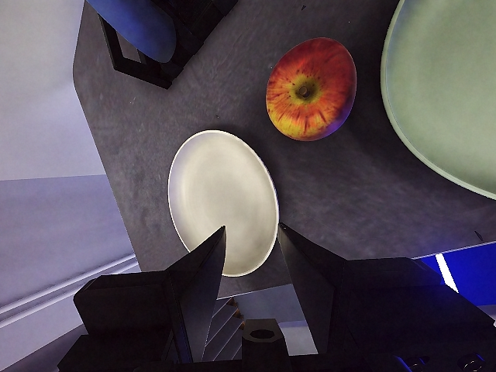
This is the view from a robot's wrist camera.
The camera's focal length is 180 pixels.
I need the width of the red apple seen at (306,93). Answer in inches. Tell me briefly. The breadth of the red apple seen at (306,93) is about 2.4 inches.
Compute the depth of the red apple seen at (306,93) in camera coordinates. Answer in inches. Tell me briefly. The z-distance from the camera to the red apple seen at (306,93) is 4.8 inches.
